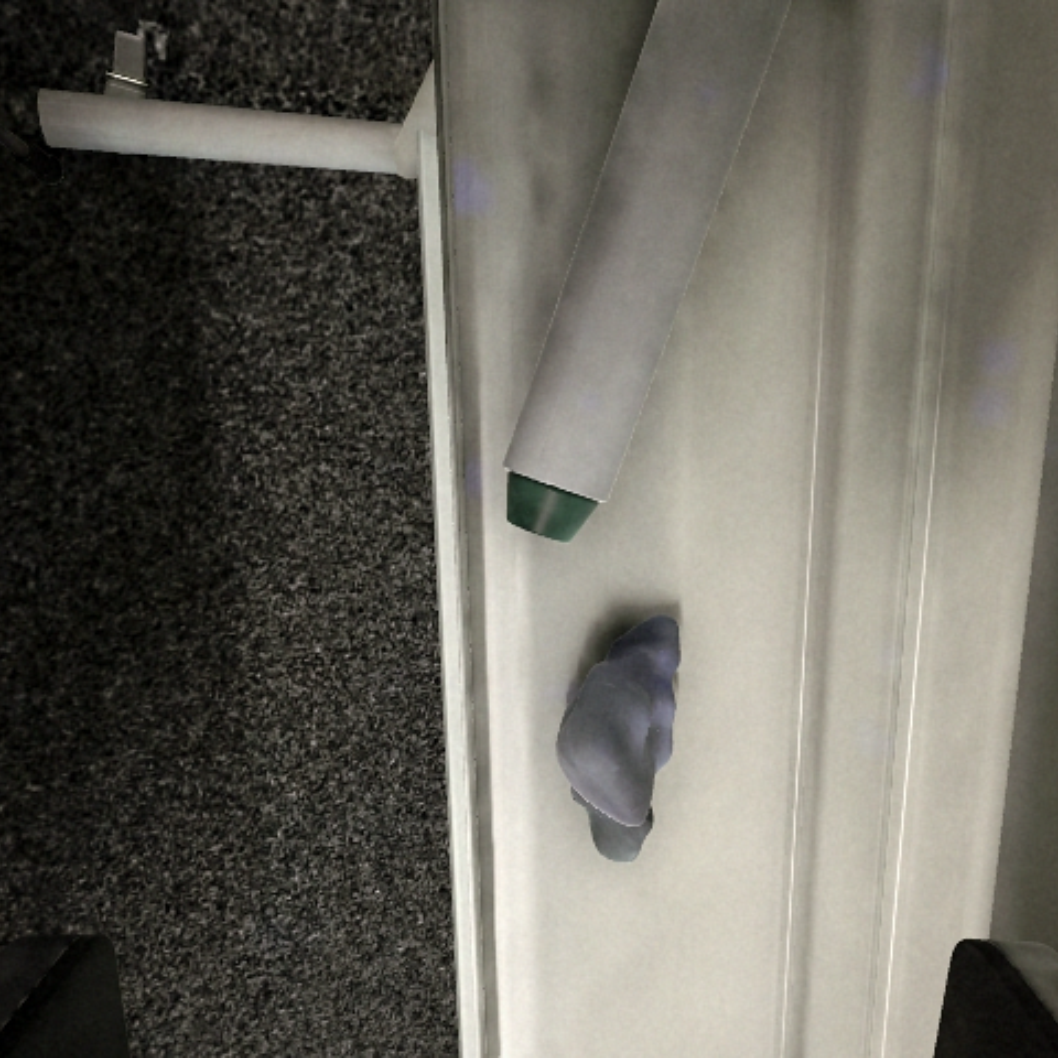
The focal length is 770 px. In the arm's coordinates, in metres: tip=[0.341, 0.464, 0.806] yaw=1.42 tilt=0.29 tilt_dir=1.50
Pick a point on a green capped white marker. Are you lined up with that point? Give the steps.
Green capped white marker: at (587, 422)
Going straight down, the gripper lands at: (314, 429)
Gap right in the picture ≈ 0.023 m
Gap up in the picture ≈ 0.047 m
Picture right, in the arm's axes = (cos(yaw), sin(yaw)) = (cos(1.42), sin(1.42)) = (0.150, 0.989)
Picture up, in the arm's axes = (-sin(yaw), cos(yaw)) = (-0.989, 0.150)
Move = gap right * picture right + gap up * picture up = 0.023 * (0.150, 0.989) + 0.047 * (-0.989, 0.150) = (-0.043, 0.030) m
New position = tip + move = (0.341, 0.464) + (-0.043, 0.030) = (0.298, 0.494) m
Distance to move = sqrt((-0.043)^2 + 0.030^2) = 0.052 m
Lined up (within 0.02 m)? 0.052 >= 0.02, so no
